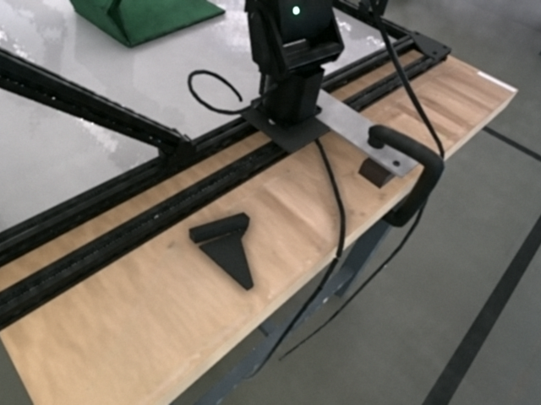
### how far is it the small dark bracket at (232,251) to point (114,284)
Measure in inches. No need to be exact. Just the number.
4

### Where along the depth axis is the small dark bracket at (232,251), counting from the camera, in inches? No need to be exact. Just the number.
13

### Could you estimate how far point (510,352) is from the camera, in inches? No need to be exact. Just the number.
45

